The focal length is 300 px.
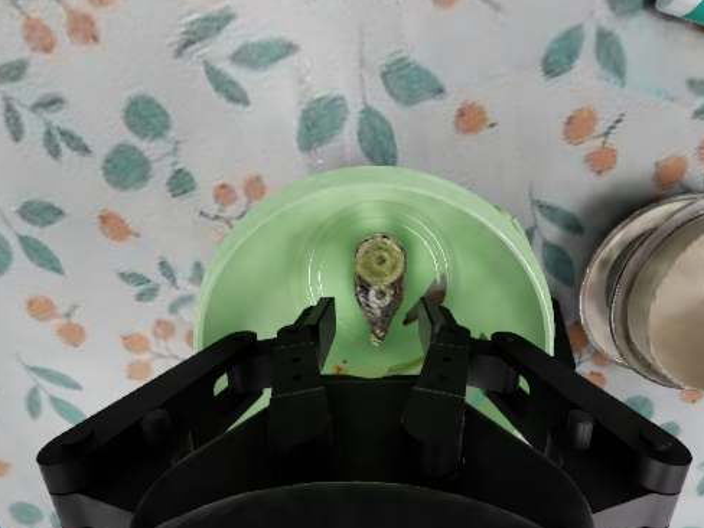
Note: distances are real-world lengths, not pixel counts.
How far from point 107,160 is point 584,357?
0.394 meters

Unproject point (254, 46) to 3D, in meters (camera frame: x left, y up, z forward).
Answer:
(0.059, 0.139, 0.204)

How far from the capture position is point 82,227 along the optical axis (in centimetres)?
24.5

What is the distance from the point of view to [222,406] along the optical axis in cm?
10.6

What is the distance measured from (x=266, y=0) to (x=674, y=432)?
469 mm

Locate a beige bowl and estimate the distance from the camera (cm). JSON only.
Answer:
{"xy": [694, 312], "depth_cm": 19.1}

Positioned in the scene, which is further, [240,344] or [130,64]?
[130,64]

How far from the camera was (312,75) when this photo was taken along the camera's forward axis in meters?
0.204

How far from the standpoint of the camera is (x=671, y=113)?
180 millimetres

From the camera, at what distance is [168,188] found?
0.231 metres

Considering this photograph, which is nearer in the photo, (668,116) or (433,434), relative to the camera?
(433,434)

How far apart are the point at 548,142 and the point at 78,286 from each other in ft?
1.206

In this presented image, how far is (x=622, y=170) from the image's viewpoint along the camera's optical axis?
0.191 metres

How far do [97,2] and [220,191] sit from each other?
0.420 feet

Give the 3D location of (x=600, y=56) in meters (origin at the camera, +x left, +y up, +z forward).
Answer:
(-0.165, 0.135, 0.179)

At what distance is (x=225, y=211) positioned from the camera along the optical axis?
23.1 centimetres

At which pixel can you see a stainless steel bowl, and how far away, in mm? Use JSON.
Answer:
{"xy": [618, 284], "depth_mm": 164}

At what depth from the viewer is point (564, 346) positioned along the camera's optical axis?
0.709 feet

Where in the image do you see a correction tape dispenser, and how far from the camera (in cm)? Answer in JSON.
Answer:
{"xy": [371, 277], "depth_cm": 21.3}
